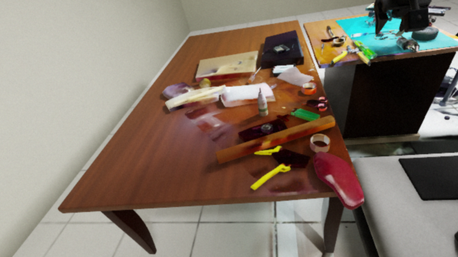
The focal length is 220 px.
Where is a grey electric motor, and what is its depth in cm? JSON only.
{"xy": [414, 46], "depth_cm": 71.9}
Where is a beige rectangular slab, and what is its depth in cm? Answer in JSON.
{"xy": [210, 69], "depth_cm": 88.3}
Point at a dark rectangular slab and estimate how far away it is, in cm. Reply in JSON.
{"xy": [272, 56], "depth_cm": 84.9}
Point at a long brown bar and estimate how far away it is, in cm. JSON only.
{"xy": [268, 140], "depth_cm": 50.8}
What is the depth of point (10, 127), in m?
0.898
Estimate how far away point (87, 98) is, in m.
1.275
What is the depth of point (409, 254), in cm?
50.6
